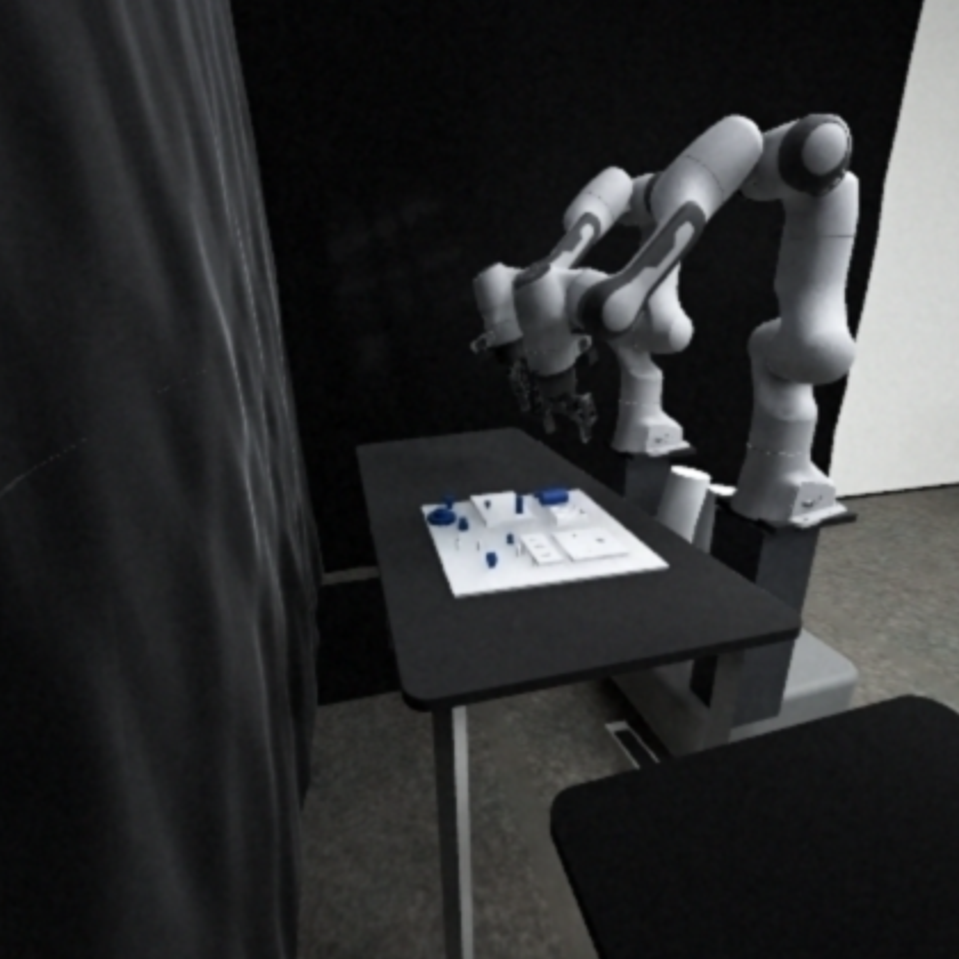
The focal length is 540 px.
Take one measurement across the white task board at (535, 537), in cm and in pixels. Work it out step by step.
True span ≈ 38.9 cm
Edges: (436, 551), (623, 525)
Span in the image = √((623 − 436)² + (551 − 525)²) = 189 px
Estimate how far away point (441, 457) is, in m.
1.58
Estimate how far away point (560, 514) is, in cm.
113.4
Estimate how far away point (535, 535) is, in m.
1.05
